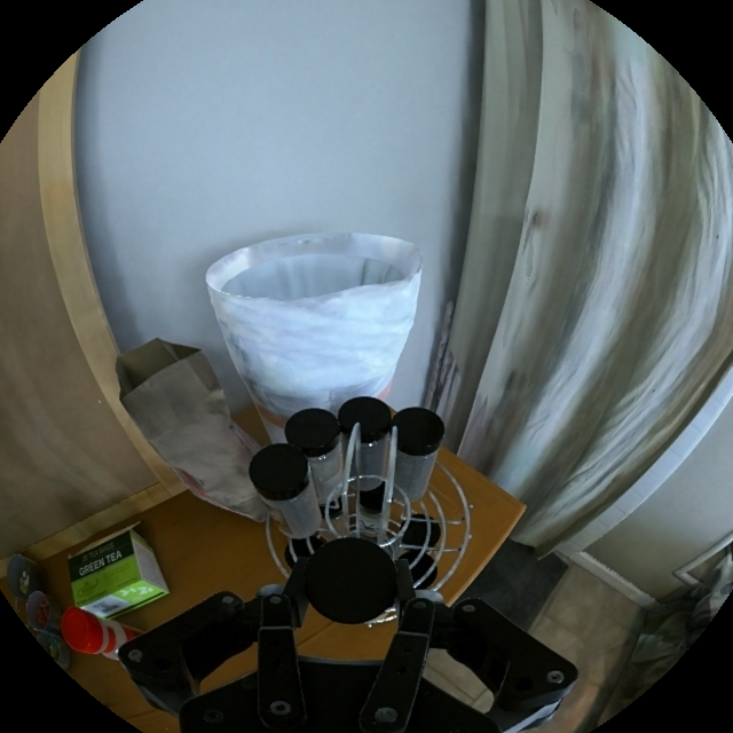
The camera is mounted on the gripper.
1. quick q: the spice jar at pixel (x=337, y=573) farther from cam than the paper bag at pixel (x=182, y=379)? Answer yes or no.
No
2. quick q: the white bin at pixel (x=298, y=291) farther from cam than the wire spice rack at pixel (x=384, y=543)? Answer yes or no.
Yes
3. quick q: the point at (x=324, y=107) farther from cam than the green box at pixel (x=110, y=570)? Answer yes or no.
Yes
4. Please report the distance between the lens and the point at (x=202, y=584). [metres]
Somewhere near 0.280m.
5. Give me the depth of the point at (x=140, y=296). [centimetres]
The point at (x=140, y=296) sits about 35.5cm away.
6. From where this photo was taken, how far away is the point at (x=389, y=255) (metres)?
0.359m from the camera.
